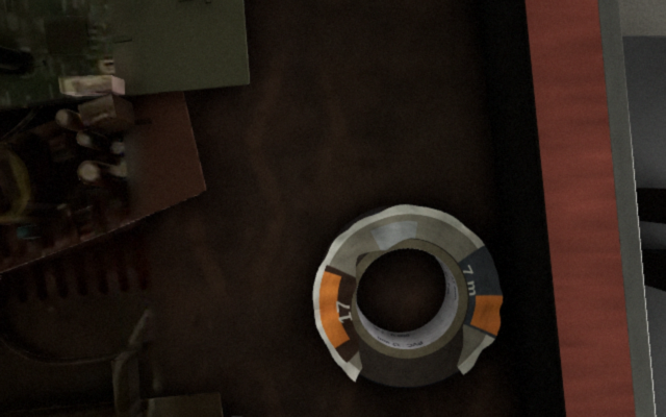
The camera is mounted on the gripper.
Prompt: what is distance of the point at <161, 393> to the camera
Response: about 0.178m

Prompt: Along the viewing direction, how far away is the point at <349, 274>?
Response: about 0.156m

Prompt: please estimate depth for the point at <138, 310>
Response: about 0.176m

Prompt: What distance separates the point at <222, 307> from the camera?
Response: about 0.176m

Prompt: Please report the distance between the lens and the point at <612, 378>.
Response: about 0.205m

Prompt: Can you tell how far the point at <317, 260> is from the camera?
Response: about 0.175m

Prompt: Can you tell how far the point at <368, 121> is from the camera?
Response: about 0.171m

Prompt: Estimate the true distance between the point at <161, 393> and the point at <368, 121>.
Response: about 0.127m

